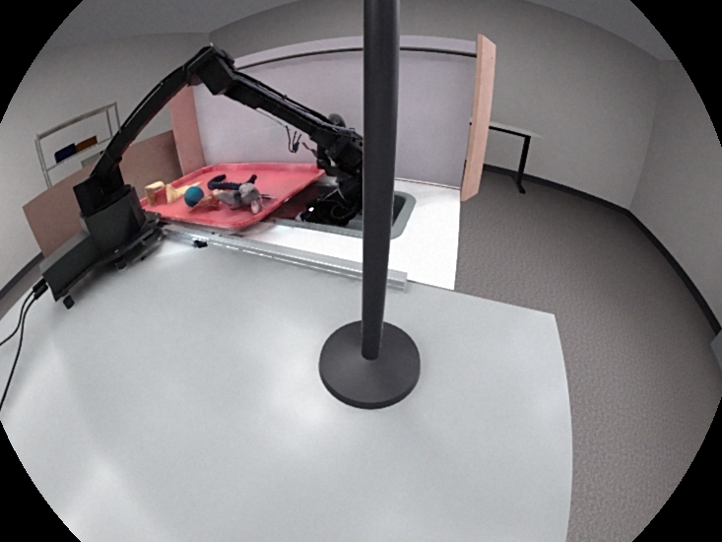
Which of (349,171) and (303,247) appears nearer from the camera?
(303,247)

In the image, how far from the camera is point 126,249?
11.15 inches

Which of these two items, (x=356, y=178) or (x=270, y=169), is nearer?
(x=356, y=178)

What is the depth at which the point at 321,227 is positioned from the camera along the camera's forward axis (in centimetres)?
35.5

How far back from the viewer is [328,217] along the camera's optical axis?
1.393ft

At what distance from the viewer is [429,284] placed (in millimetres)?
269

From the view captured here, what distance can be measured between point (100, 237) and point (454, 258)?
49.8 cm

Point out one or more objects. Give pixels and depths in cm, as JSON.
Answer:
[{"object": "gray animal", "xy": [242, 198], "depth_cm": 38.9}, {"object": "yellow cloth", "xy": [173, 194], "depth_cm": 46.4}]

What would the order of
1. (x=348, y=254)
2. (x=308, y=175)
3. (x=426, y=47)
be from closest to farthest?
(x=348, y=254) < (x=426, y=47) < (x=308, y=175)

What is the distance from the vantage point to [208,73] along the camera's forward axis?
0.647ft

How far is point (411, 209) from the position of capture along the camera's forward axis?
40.4 cm

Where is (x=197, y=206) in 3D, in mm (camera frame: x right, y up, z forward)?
(-290, 115, 401)

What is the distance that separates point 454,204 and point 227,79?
39.2cm

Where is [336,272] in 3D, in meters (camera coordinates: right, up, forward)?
(-0.026, -0.002, 0.279)

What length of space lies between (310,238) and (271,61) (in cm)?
42.6

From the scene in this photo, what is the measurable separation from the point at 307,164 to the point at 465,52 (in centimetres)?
40.3

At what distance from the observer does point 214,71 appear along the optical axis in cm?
19.8

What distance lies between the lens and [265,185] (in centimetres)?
49.3
